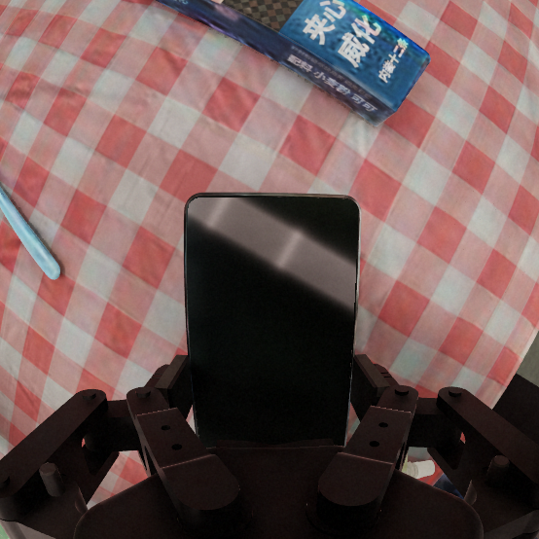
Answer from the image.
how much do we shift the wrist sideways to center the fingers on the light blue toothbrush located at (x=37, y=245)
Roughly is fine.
17 centimeters to the left
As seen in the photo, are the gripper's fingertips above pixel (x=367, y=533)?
yes
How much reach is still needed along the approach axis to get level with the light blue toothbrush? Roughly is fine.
7 centimeters
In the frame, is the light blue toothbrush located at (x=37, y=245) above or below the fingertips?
above
